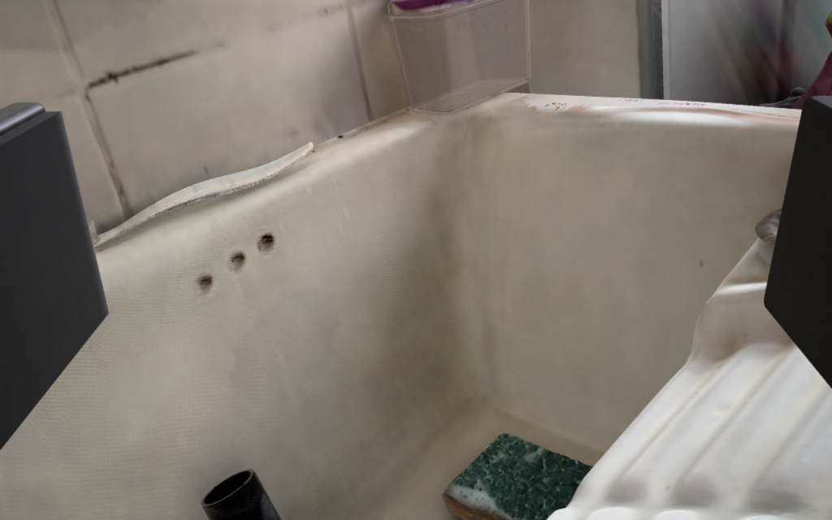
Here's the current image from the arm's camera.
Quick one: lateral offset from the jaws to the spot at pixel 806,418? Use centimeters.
14.3 right
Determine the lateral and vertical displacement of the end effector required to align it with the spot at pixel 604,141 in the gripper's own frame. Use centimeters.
11.9 right and 11.4 down
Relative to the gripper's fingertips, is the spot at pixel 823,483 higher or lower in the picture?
lower
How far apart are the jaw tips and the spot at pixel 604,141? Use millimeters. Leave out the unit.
447
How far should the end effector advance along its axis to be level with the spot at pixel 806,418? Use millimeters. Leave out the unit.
144
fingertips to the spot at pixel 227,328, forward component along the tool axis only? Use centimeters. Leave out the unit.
32.0
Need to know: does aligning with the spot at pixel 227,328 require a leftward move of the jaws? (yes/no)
yes
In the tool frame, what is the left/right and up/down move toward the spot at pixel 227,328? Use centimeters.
13.0 left and 21.2 down
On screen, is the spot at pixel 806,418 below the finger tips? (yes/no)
yes
